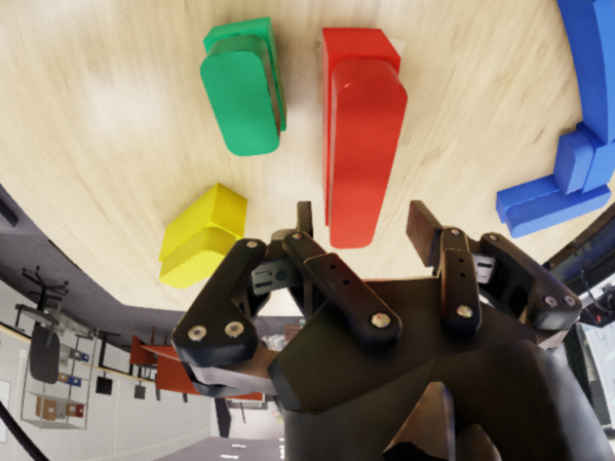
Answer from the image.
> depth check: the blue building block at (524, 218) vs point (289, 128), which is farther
The blue building block at (524, 218).
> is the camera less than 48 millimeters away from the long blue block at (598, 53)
No.
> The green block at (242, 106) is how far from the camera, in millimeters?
125 millimeters.
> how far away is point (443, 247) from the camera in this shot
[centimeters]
11.3 centimeters.
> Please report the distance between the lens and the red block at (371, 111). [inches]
4.3 inches.
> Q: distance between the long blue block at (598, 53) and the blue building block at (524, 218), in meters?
0.159 meters.
